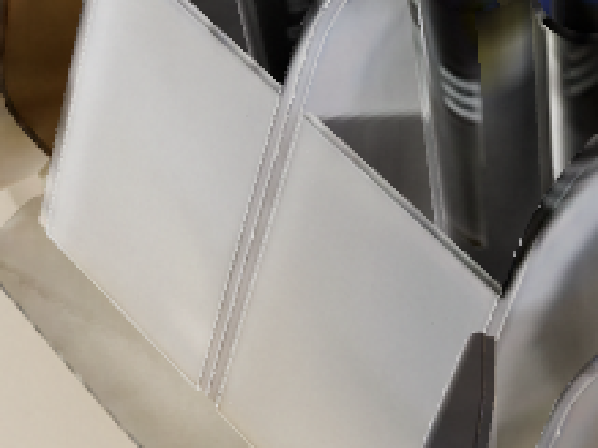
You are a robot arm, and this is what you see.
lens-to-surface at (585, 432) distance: 0.297 meters
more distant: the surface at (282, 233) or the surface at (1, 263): the surface at (1, 263)
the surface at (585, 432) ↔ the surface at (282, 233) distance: 0.059 meters
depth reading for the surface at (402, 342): 0.310 meters
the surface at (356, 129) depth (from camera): 0.326 meters
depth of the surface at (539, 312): 0.298 meters
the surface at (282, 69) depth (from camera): 0.344 meters
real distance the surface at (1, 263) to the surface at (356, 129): 0.219 meters
